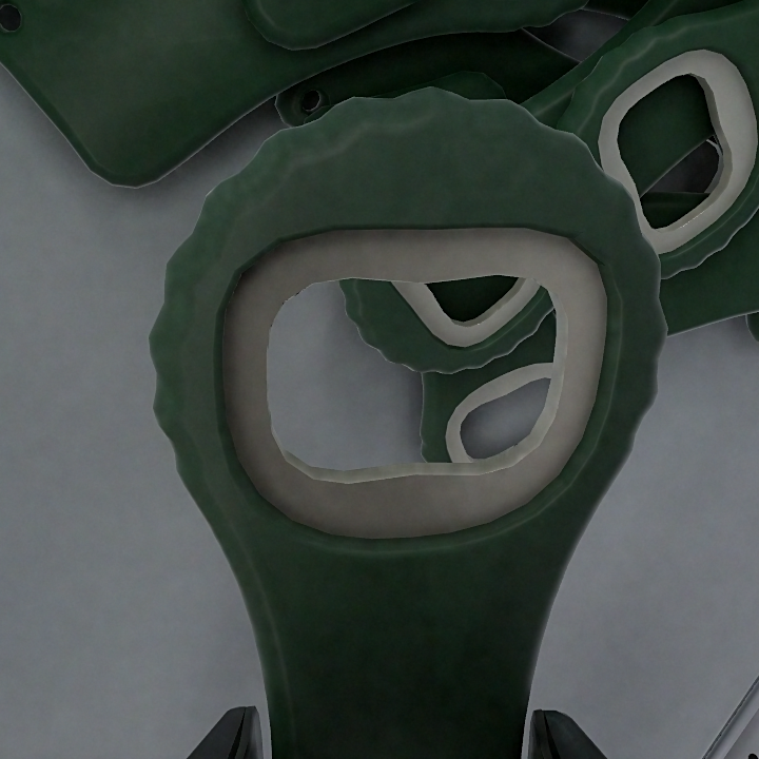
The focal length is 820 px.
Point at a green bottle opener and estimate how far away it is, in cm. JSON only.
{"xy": [411, 594], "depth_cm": 7.7}
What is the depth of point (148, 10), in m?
0.12
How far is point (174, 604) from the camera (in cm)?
19.6
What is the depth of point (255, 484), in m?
0.07
